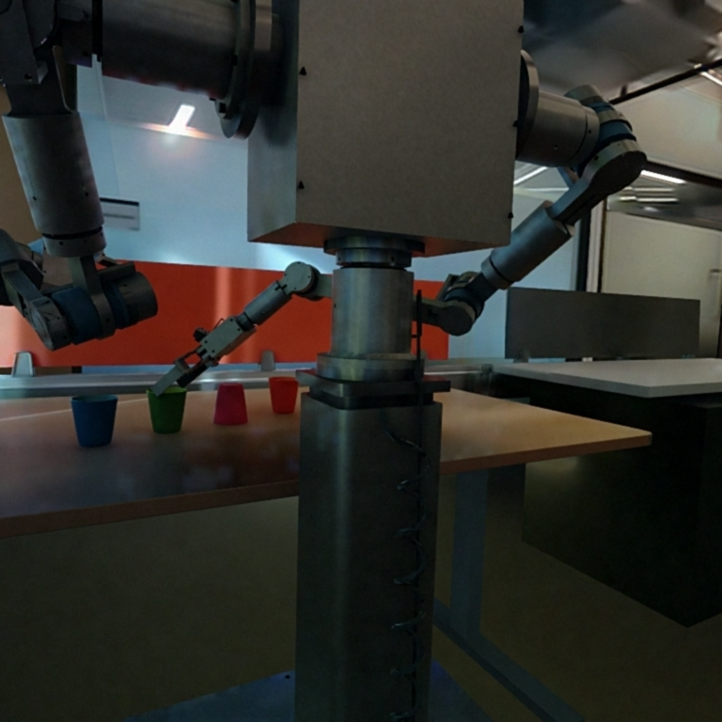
What's the depth of the blue plastic cup at column 100, row 408 in this frame? Use a full sentence.
From where the picture was taken, the blue plastic cup at column 100, row 408 is about 92.5 cm away.
Determine the distance from the red plastic cup at column 284, row 390 to the pink plastic cup at column 227, row 413. Use a full sentence.
The distance separating the red plastic cup at column 284, row 390 and the pink plastic cup at column 227, row 413 is roughly 17.1 cm.
Tell me the distance from the camera to the red plastic cup at column 284, row 390. Use a full sentence.
Measured from the camera, the red plastic cup at column 284, row 390 is 127.5 cm away.
What is the depth value of the green plastic cup at column 166, row 404? Use a full sentence.
The estimated depth of the green plastic cup at column 166, row 404 from the camera is 103.7 cm.
Depth of the pink plastic cup at column 227, row 413 from the viewer? Use a full sentence.
From the viewpoint of this photo, the pink plastic cup at column 227, row 413 is 114.4 cm away.
How far does the spot at pixel column 243, row 703 lie from the point of view of this shot? Use a full sentence.
The z-distance from the camera to the spot at pixel column 243, row 703 is 89.9 cm.
Need depth of the spot at pixel column 394, row 450 from the camera. Use a full sentence.
By my estimate, the spot at pixel column 394, row 450 is 60.7 cm from the camera.
How far into the scene is the spot at pixel column 326, row 132, counting from the camera? Use a full sentence.
The depth at the spot at pixel column 326, row 132 is 51.3 cm.
